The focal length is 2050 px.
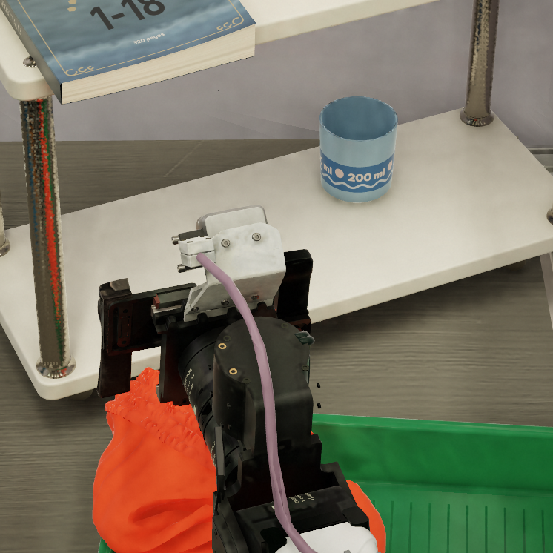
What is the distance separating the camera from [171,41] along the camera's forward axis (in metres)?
1.417

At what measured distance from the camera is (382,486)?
1603 mm

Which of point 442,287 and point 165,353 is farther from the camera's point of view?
point 442,287

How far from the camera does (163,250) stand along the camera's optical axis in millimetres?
1725

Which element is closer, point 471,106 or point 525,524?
point 525,524

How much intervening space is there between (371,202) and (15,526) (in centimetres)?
43.3

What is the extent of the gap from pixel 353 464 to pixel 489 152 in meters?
0.376

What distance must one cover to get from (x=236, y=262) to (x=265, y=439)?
4.82 inches

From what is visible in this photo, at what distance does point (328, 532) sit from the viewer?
1191 millimetres

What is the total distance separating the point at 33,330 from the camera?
1646mm

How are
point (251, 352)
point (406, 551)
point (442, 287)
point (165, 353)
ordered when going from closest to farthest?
point (251, 352) → point (165, 353) → point (406, 551) → point (442, 287)

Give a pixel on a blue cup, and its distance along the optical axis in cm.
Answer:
(358,151), 173.6 cm

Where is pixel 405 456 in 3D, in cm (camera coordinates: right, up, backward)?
(10.0, -13.9, -158.7)

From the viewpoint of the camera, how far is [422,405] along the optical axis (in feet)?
5.508

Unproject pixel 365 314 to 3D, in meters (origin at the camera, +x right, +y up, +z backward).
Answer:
(0.077, -0.033, -1.766)

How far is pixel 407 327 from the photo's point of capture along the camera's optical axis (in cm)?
175.4

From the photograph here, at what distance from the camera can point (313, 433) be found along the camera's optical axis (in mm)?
1534

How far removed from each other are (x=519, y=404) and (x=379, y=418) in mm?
158
